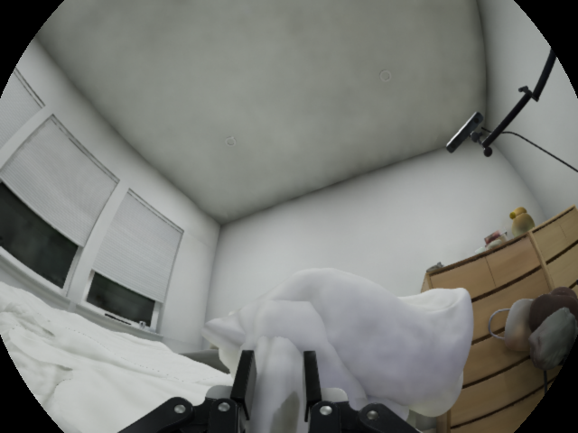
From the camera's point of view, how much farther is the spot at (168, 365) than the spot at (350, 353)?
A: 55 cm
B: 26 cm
A
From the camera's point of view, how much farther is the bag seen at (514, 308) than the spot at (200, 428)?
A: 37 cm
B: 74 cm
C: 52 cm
C
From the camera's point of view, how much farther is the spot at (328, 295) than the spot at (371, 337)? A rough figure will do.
3 cm.
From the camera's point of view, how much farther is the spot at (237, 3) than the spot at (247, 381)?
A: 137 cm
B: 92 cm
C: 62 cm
B
